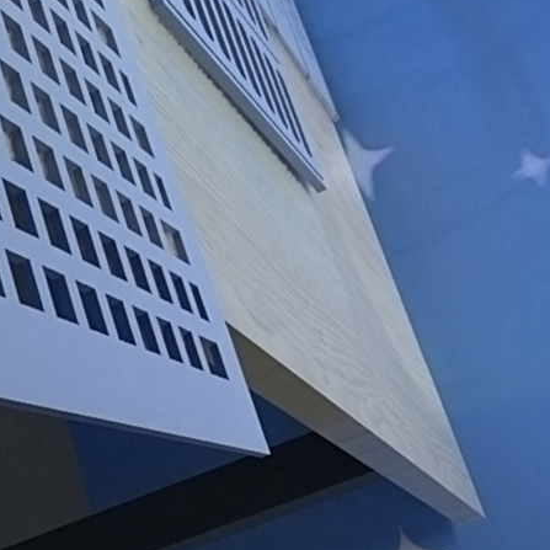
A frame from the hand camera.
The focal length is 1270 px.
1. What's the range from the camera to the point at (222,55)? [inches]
22.8
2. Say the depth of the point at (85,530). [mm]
918
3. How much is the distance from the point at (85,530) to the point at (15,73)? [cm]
66.3
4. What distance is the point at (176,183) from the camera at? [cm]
41.3
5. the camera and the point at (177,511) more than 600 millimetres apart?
yep
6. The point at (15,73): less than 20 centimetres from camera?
nope
